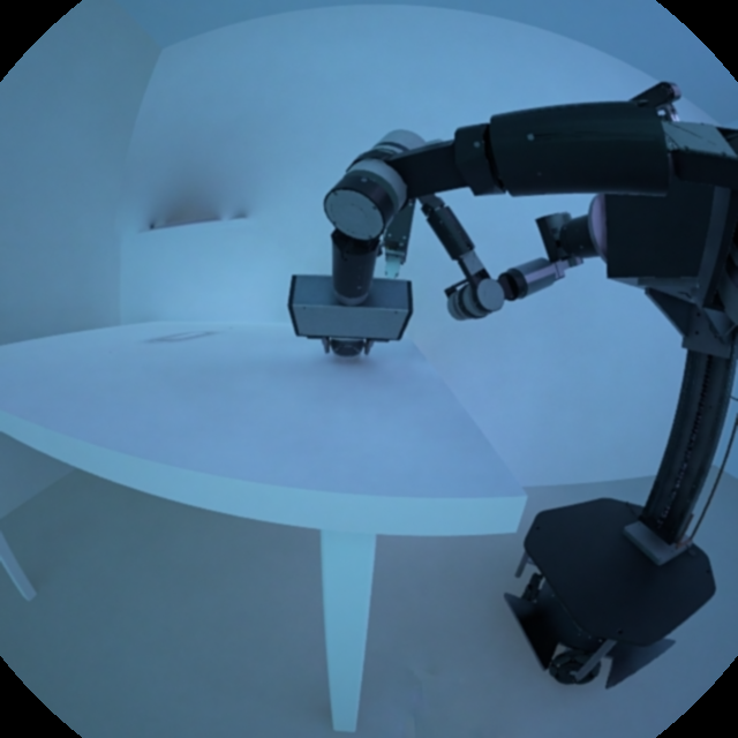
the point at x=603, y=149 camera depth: 11 centimeters
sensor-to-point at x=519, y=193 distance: 18 centimeters
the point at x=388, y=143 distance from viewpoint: 24 centimeters
